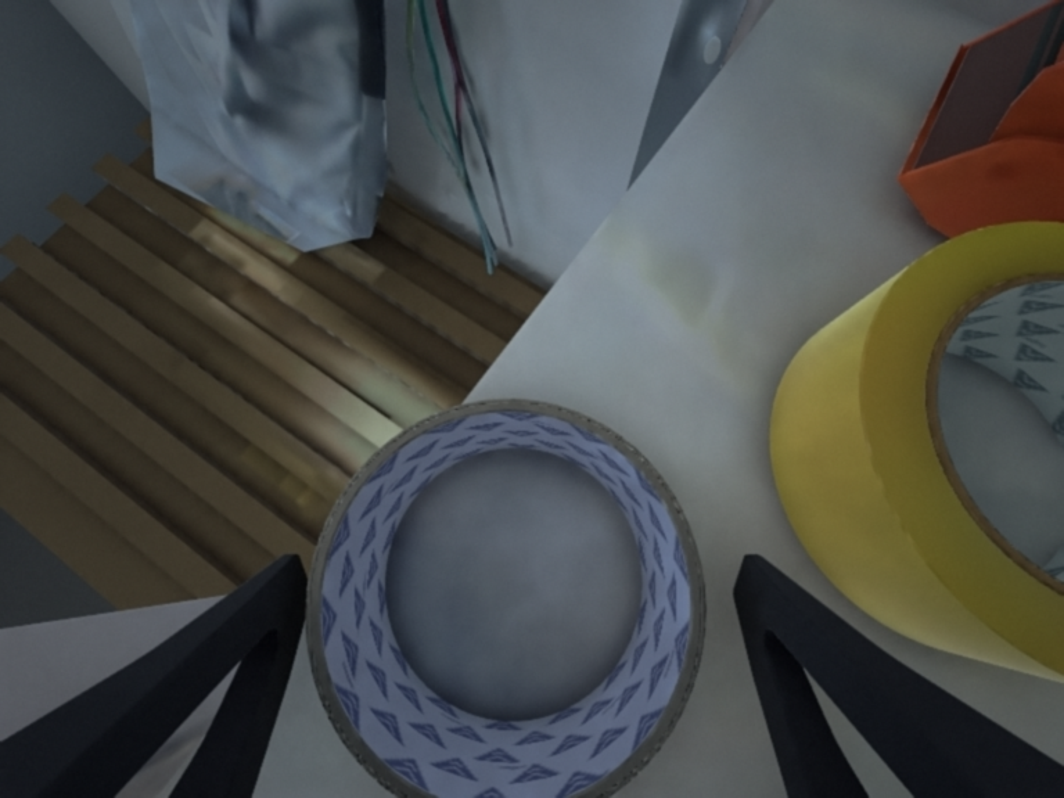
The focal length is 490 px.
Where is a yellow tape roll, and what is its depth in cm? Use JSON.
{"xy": [870, 412], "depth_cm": 11.1}
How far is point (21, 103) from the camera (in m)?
1.058
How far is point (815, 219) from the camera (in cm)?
17.8
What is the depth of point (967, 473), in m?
0.152
